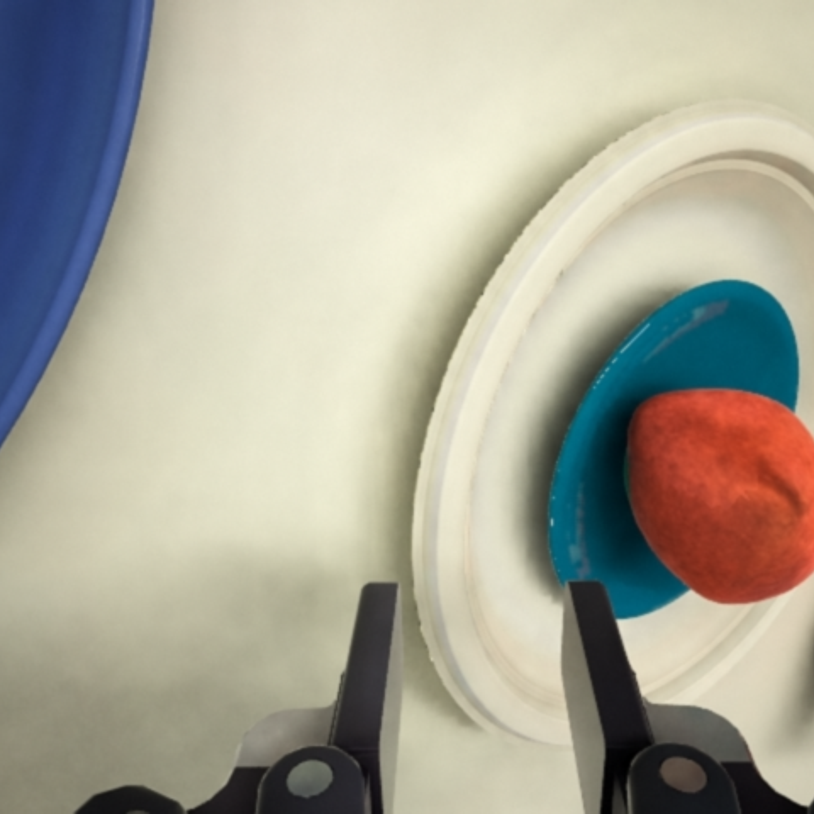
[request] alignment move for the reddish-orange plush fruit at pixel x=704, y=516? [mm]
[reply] Right: 49mm / up: 3mm
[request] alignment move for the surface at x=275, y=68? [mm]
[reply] Left: 36mm / up: 92mm
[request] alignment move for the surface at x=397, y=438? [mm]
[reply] Left: 18mm / up: 18mm
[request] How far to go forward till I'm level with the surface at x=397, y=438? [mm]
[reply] 43mm
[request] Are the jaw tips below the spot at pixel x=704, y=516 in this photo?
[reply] Yes
